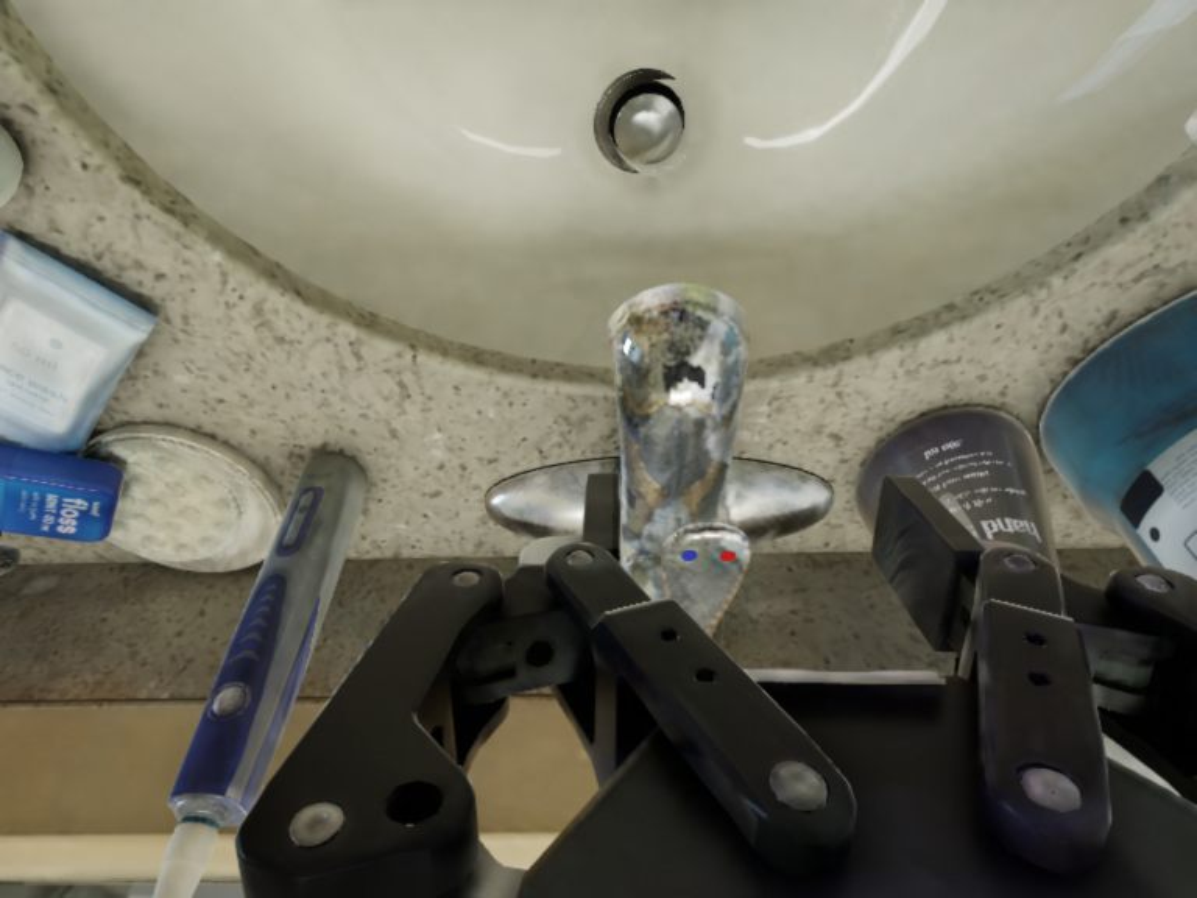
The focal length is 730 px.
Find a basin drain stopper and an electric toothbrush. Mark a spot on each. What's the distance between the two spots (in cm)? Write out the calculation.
Basin drain stopper: at (639, 139), depth ~ 37.2 cm
Electric toothbrush: at (332, 507), depth ~ 30.4 cm
Gap in the image plane ~ 22.6 cm
Depth gap = 37.2 - 30.4 = 6.8 cm
Total distance = sqrt(gap in the image plane**2 + depth gap**2) = sqrt(22.6**2 + 6.8**2) = 23.6 cm
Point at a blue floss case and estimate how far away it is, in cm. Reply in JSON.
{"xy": [53, 493], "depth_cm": 29.6}
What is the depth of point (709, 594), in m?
0.20
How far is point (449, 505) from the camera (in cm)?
35.0
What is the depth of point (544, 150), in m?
0.38
